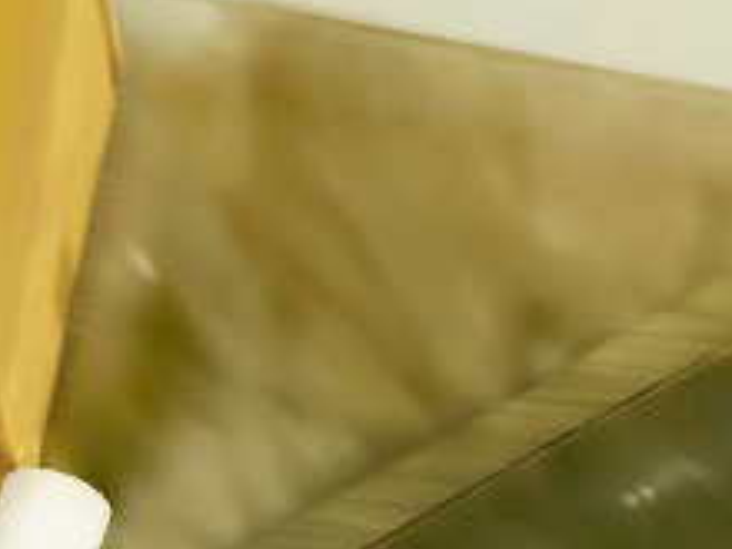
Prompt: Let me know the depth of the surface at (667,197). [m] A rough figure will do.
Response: 2.9m

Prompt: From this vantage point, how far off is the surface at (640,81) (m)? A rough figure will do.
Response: 2.9m

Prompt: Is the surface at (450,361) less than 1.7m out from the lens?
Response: No

